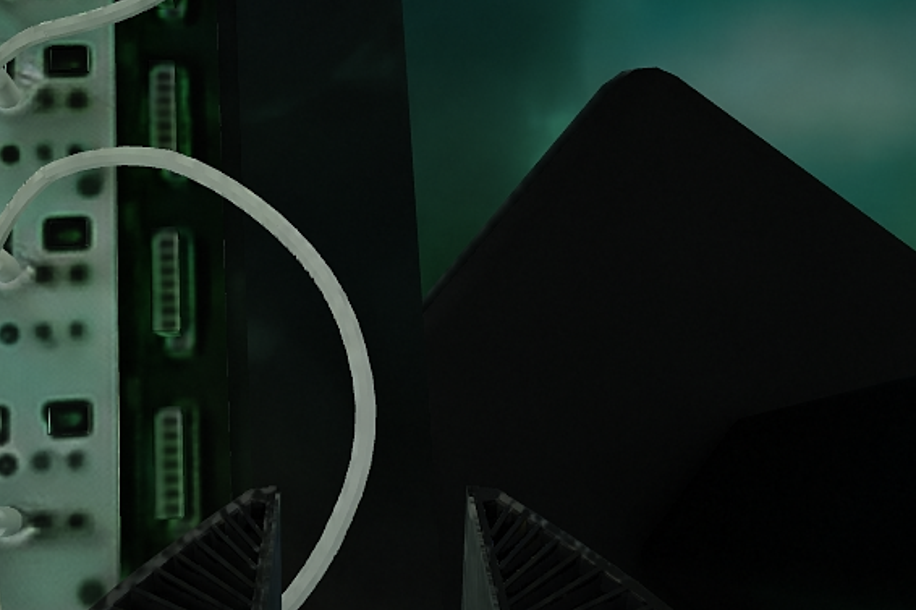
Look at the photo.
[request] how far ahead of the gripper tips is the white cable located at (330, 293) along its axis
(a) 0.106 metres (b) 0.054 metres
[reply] b
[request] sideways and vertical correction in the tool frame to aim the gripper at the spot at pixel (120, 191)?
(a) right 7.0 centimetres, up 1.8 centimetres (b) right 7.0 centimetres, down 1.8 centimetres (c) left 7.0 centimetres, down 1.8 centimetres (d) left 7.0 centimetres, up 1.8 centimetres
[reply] d
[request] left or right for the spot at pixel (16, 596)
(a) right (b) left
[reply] b
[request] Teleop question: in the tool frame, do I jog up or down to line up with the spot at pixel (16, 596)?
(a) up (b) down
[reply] b
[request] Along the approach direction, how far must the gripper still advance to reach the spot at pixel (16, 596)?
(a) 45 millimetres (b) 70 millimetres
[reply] b
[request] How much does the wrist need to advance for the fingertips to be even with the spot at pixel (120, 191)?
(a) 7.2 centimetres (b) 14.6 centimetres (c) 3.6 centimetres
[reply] b
